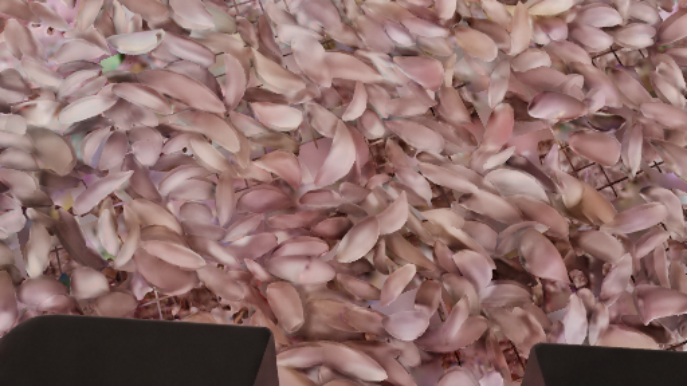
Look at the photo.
closer to camera: the loose clove at pixel <659, 298> or the spot at <415, 78>? Return JSON.
Answer: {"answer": "loose clove at pixel <659, 298>"}
Please report the distance between the lens and the pale pink flake at pixel <140, 98>. Give it in inches. Return JSON.
Answer: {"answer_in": 12.3}
At what distance from the camera does the spot at <600, 245> appear (inches)? Return JSON.
Answer: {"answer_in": 11.6}
Find the distance between the spot at <481, 303> and the pale pink flake at pixel <140, 98>. Give it in inches. Return JSON.
Answer: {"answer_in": 6.6}
